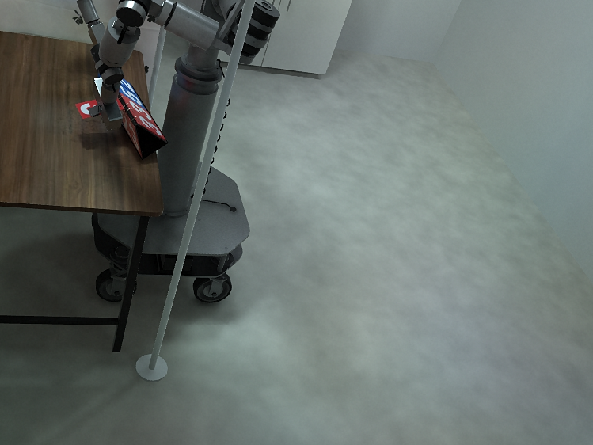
1. i need the depth for the spot at pixel (x=237, y=390)
A) 1.44m
B) 2.69m
B
2. depth from camera for the spot at pixel (x=279, y=417)
A) 5.73m
B) 1.81m
C) 3.90m
D) 2.65m
D
3. Check: the spot at pixel (x=319, y=270) nearer than 2m to camera?
A) No
B) Yes
A
4. Between the spot at pixel (x=279, y=417) and the spot at pixel (x=147, y=261), how far is it?
A) 0.76m
B) 0.44m
A
5. Who's closer to the camera, the spot at pixel (x=191, y=39) or the spot at pixel (x=355, y=249)?
A) the spot at pixel (x=191, y=39)
B) the spot at pixel (x=355, y=249)
A
6. Work out how far the spot at pixel (x=147, y=261) is from the camera's viewpoint.
A) 2.70m
B) 1.50m
C) 0.84m
A
7. Would you say the spot at pixel (x=422, y=256) lies more than 2m from where the camera is?
A) Yes
B) No
A
